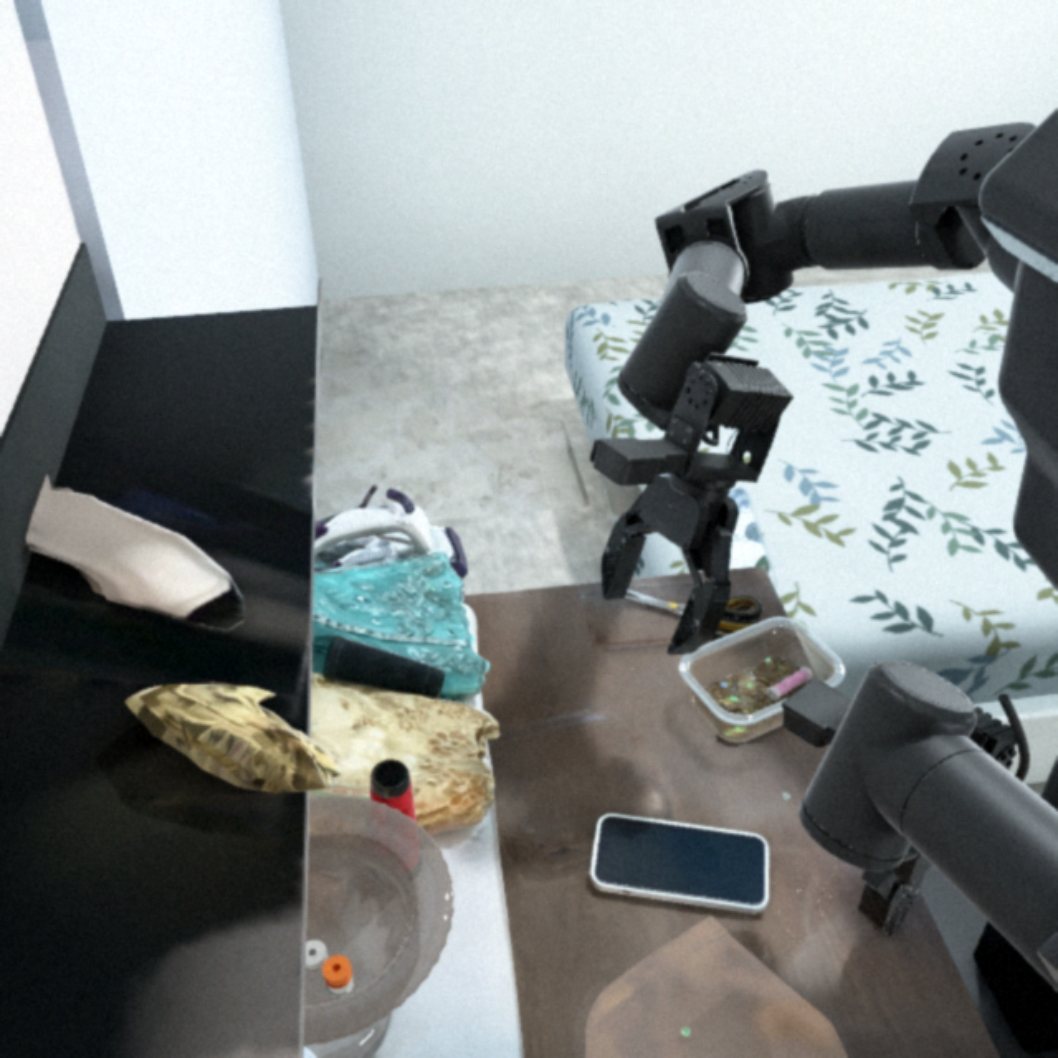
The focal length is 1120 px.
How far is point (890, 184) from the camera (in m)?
1.103
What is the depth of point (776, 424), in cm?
100.8
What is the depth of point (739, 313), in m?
1.000
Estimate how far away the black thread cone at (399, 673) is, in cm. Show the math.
True size ≈ 11.7 cm
Endpoints: (325, 655), (442, 684)
Apparent size = √((442 - 325)² + (684 - 655)²) = 121 px
Distance from the camera = focal length · true size / apparent size = 1120 · 11.7 / 121 = 108.3 cm
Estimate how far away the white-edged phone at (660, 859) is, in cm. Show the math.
True size ≈ 16.0 cm
Endpoints: (593, 850), (768, 875)
Apparent size = √((768 - 593)² + (875 - 850)²) = 177 px
Distance from the camera = focal length · true size / apparent size = 1120 · 16.0 / 177 = 101.2 cm
